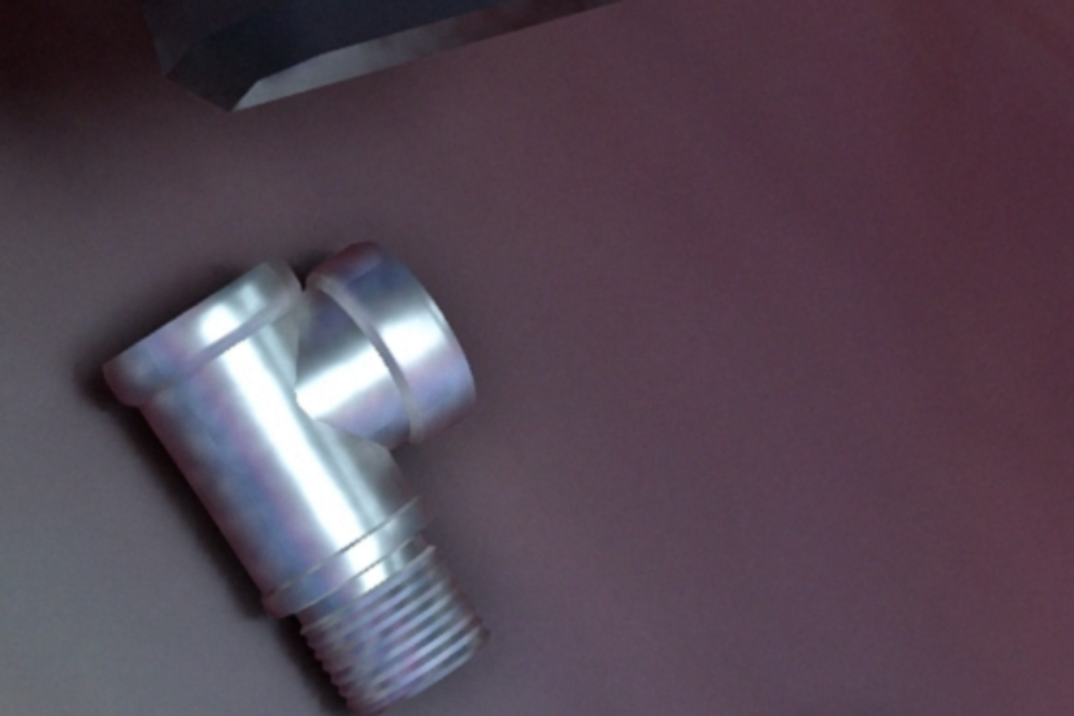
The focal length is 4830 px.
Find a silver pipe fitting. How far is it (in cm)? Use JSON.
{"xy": [306, 378], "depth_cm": 57.2}
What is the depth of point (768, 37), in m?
0.62
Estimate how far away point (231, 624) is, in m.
0.59
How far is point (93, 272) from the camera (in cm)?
59.3
